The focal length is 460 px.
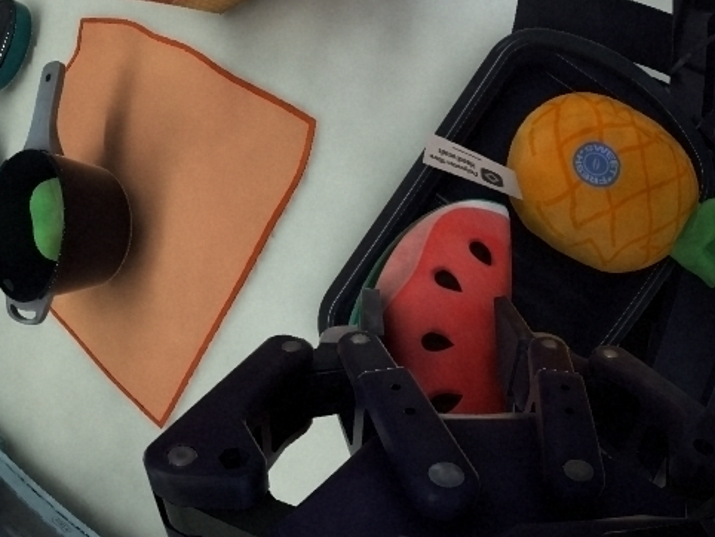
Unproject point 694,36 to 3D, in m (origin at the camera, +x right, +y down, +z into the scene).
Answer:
(0.848, -0.575, 0.836)

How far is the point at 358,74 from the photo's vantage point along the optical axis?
0.937ft

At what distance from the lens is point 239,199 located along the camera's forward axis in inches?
12.33

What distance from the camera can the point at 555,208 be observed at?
195mm

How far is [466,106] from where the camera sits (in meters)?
0.238

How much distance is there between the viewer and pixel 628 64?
211mm

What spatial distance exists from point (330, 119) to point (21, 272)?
0.281 meters

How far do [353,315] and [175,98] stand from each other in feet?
0.837

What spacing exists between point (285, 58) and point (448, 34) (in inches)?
4.46

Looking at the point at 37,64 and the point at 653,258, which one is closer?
the point at 653,258

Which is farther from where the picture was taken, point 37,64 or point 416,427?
point 37,64

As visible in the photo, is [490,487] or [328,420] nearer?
[490,487]

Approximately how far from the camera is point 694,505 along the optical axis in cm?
7.3

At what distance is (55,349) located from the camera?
1.265ft

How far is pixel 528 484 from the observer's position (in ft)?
0.255

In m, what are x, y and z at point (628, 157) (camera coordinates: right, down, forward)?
(0.119, -0.048, 0.176)

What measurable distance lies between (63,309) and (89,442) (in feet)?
0.447
